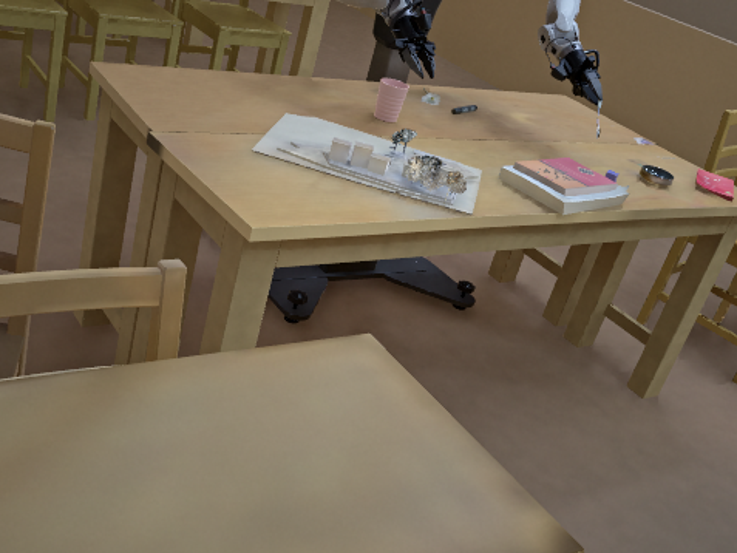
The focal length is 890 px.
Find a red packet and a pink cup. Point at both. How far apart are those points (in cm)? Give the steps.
Red packet: at (720, 190), depth ≈ 264.1 cm
Pink cup: at (397, 93), depth ≈ 238.8 cm
Gap across the image ≈ 100.1 cm
Depth gap = 264.1 - 238.8 = 25.3 cm
Straight-line distance = √(gap across the image² + depth gap²) = √(100.1² + 25.3²) = 103.2 cm
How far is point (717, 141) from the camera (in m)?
3.17
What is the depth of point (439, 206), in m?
1.97
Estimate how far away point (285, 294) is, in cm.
290.4
